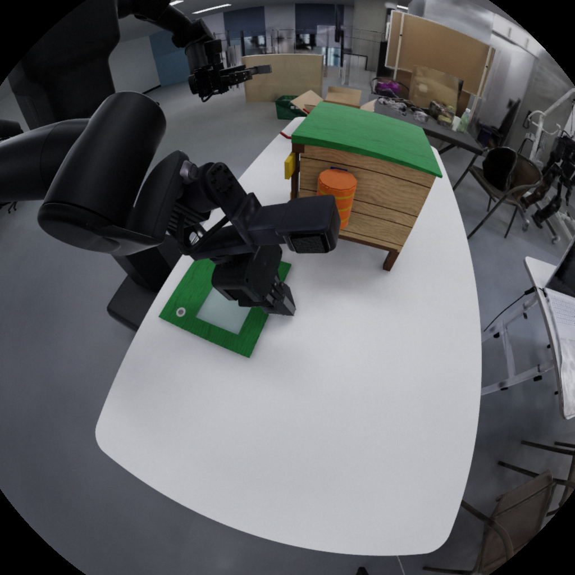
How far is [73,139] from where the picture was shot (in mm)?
105

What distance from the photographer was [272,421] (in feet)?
0.948

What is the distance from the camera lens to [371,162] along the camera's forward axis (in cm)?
25.7

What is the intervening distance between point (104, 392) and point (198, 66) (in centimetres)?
157.4

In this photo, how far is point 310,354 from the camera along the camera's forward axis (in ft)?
1.113

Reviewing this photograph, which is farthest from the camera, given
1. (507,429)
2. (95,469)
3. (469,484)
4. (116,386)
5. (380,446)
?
(507,429)

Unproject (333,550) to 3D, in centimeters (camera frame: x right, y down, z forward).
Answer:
(6.1, 35.3, 18.2)

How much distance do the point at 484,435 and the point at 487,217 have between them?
4.831 feet

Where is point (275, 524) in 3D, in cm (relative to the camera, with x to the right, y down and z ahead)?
(-1.5, 31.0, 20.9)

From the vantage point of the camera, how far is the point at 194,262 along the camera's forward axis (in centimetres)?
42.4

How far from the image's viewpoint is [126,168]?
12.9 centimetres

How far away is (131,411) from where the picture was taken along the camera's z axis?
0.285 meters

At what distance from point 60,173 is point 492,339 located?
1.788m

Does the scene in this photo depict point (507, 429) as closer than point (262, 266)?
No

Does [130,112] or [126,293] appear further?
[126,293]

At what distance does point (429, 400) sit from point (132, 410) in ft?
1.484

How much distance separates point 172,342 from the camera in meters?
0.348
